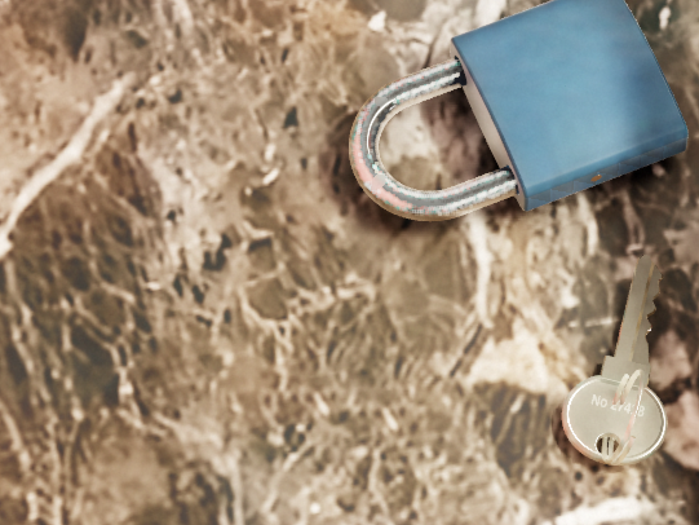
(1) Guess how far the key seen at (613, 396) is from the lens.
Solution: About 46.5 cm from the camera.
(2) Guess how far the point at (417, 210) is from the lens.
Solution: About 47.5 cm from the camera.
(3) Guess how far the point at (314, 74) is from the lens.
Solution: About 50.0 cm from the camera.
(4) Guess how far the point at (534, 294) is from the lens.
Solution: About 47.7 cm from the camera.
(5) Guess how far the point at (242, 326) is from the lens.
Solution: About 47.7 cm from the camera.
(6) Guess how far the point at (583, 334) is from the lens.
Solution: About 47.3 cm from the camera.
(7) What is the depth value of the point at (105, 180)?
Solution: 49.2 cm or so.
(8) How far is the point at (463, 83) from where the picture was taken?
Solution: I'd estimate 48.8 cm.
